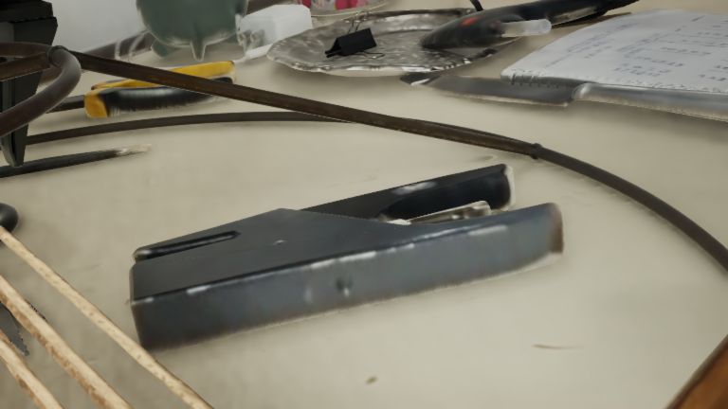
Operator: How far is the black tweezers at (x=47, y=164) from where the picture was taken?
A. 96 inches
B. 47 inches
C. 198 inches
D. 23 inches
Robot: D. 23 inches
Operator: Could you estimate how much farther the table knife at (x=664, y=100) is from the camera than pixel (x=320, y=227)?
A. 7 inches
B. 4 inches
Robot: B. 4 inches
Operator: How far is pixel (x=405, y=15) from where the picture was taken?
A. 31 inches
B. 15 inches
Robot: A. 31 inches
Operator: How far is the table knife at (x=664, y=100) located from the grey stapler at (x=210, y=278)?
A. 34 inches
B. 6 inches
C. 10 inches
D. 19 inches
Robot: C. 10 inches
